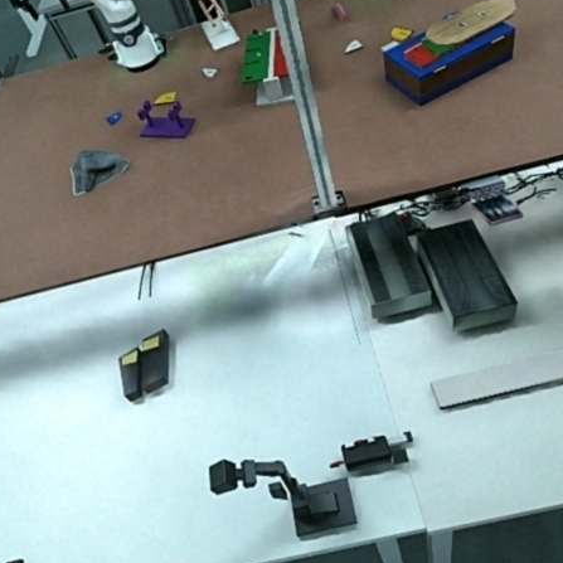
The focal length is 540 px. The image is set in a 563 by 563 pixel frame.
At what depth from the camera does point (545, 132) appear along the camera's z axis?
4.433 feet

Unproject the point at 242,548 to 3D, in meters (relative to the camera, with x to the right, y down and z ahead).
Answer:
(-0.068, 0.447, 0.989)

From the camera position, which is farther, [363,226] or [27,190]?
[27,190]

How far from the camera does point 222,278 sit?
1.32m

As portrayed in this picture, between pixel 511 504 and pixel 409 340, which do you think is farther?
pixel 409 340

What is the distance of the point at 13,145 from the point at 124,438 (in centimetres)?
124.0

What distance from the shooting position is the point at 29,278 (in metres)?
1.45

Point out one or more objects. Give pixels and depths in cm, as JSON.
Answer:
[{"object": "blue gray towel", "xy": [102, 169], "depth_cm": 162.0}, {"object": "deck", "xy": [503, 11], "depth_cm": 147.6}, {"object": "large rectangular box", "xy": [469, 63], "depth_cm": 147.3}]

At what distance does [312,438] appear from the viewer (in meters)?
1.06

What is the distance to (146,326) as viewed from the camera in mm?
1292

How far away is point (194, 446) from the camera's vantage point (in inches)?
43.55

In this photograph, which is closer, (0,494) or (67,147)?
(0,494)

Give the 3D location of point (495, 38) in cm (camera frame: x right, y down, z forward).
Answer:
(60.6, -68.7, 145.0)

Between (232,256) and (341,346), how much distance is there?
37.7 centimetres

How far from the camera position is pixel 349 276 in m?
1.25

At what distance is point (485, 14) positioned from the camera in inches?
58.67

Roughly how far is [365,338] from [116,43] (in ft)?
4.84

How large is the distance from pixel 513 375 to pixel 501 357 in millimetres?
49
